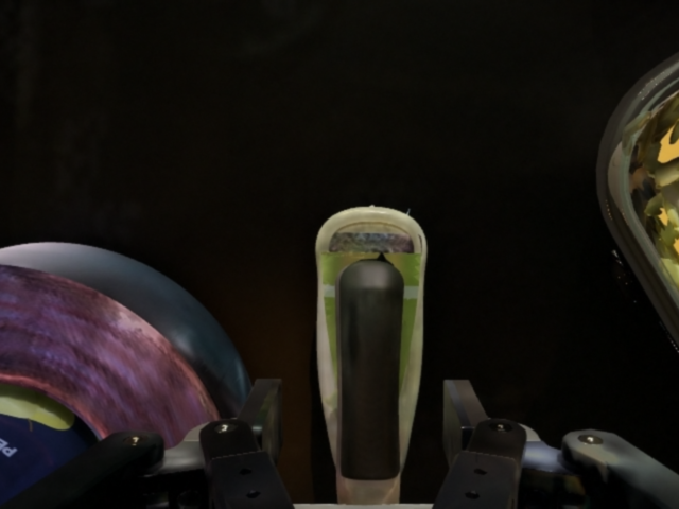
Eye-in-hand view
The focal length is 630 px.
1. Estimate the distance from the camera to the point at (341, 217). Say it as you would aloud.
Two hundred fourteen millimetres.
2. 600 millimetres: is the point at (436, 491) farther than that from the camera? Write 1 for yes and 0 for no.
0
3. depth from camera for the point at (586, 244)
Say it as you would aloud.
Two hundred thirty-nine millimetres.
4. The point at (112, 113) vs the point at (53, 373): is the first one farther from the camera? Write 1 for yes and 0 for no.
1
